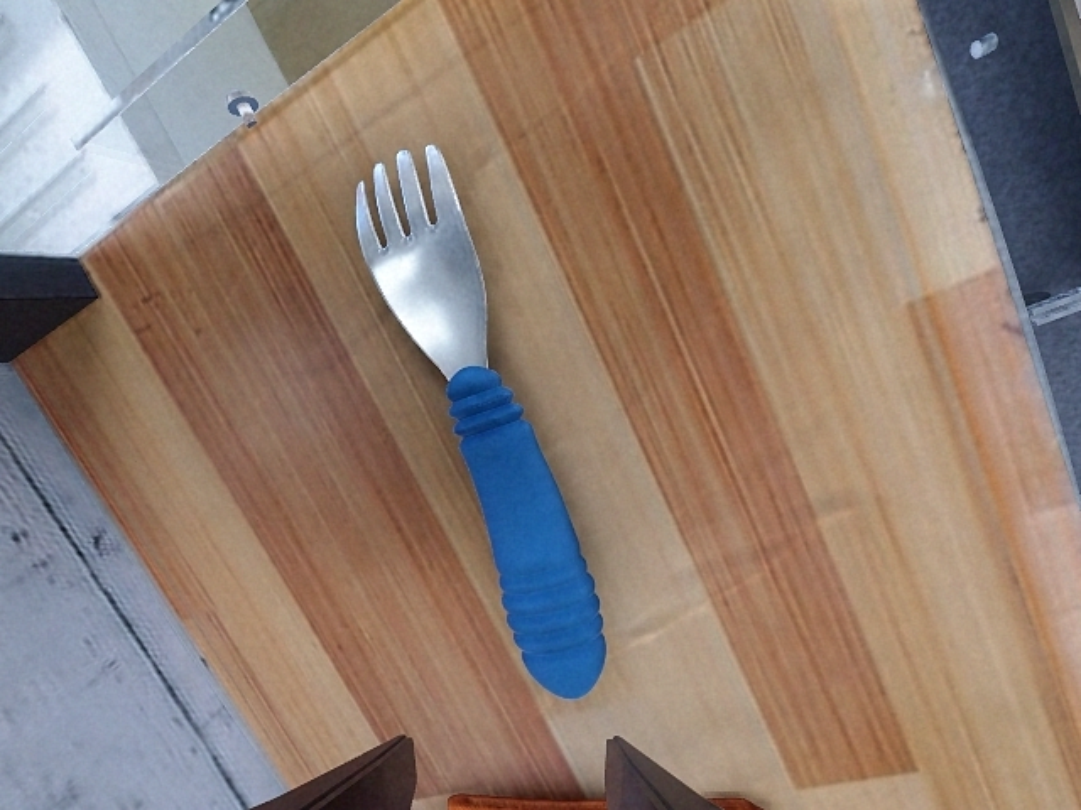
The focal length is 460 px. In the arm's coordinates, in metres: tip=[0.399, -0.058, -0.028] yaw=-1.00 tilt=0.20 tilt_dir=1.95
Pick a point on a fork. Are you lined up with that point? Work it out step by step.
Fork: pixel (487, 417)
Where the gripper would land: (536, 657)
Error right in the picture ~ -0.014 m
Error up in the picture ~ 0.056 m
Picture right, in the arm's axes = (cos(yaw), sin(yaw)) = (cos(-1.00), sin(-1.00)) = (0.540, -0.841)
Picture up, in the arm's axes = (-sin(yaw), cos(yaw)) = (0.841, 0.540)
Move = error right * picture right + error up * picture up = -0.014 * (0.540, -0.841) + 0.056 * (0.841, 0.540) = (0.040, 0.042) m
New position = tip + move = (0.399, -0.058) + (0.040, 0.042) = (0.439, -0.016) m
Length of the move = sqrt(0.040**2 + 0.042**2) = 0.058 m
Lined up (within 0.02 m)? 0.058 >= 0.02, so no
